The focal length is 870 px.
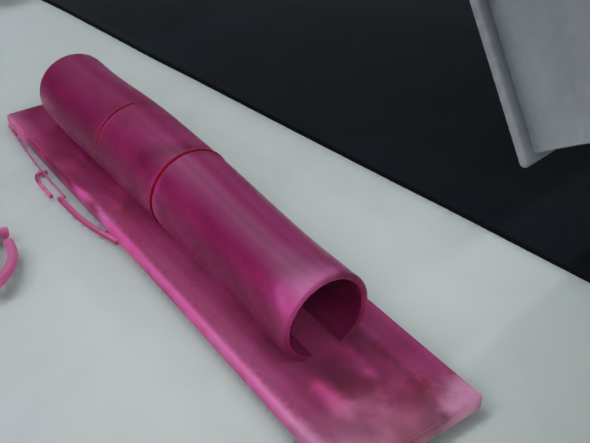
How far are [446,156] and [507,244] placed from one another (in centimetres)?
5.0

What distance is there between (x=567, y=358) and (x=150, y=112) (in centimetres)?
14.3

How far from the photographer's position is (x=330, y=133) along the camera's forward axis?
318 millimetres

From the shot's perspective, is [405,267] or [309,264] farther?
[405,267]

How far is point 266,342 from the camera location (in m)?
0.226

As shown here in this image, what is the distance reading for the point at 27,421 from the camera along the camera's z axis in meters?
0.210

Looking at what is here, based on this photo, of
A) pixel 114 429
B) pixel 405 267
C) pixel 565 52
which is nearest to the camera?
pixel 114 429

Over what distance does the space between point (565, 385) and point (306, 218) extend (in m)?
0.097

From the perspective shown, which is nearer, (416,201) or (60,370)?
(60,370)

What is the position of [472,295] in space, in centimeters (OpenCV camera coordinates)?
(5.1, 2.1, 25.0)

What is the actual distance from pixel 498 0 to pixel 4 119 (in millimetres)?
188

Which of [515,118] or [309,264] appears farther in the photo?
[515,118]

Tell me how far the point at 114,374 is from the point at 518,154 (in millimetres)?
128

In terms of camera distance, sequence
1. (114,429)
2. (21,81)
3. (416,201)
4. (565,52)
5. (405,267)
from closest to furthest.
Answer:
(114,429) → (565,52) → (405,267) → (416,201) → (21,81)

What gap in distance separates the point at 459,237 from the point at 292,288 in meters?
0.082

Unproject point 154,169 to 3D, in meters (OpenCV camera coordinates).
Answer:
(-0.041, -0.015, 0.253)

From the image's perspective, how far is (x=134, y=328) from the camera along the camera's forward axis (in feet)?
0.777

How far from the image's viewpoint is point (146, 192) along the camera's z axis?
256 mm

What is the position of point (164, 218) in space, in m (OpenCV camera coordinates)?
(-0.037, -0.001, 0.250)

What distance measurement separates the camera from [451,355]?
0.754 feet

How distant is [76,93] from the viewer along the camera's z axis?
29.0 centimetres

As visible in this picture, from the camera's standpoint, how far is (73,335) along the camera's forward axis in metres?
0.234

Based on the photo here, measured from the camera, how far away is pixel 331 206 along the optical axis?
0.285m
